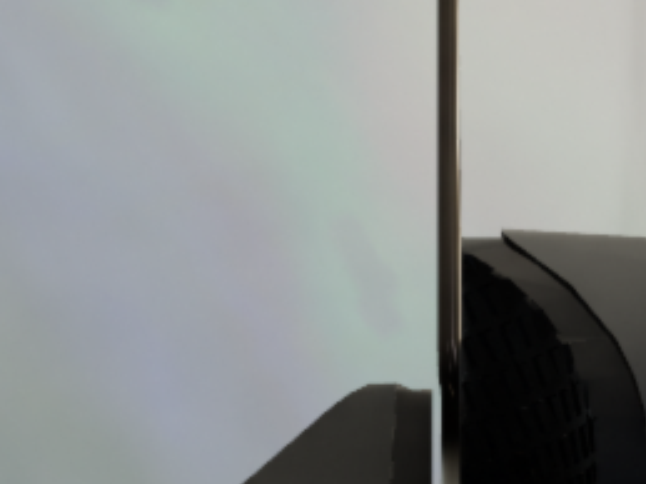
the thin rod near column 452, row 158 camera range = 0.134 m
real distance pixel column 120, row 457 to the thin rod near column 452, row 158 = 0.131 m
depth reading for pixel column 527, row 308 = 0.097 m
